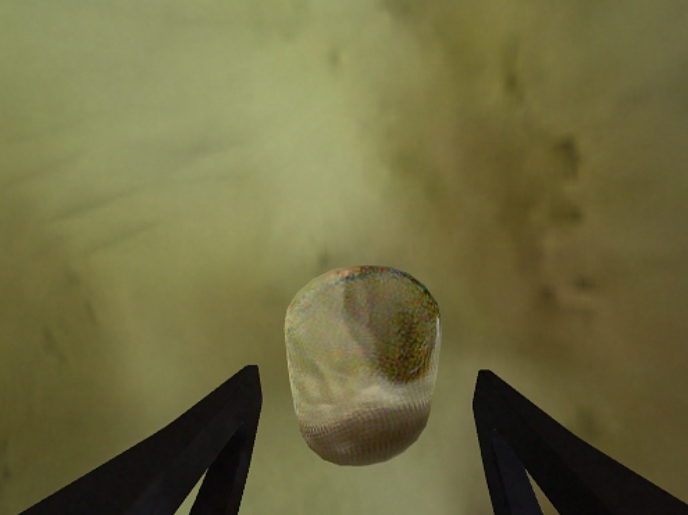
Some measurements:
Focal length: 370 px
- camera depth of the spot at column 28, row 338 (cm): 13.1
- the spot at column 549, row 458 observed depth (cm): 6.4
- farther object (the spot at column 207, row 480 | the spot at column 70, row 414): spot at column 70, row 414
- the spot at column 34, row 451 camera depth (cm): 13.0
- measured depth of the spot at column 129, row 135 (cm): 12.5
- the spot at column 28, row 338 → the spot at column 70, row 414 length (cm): 3.0
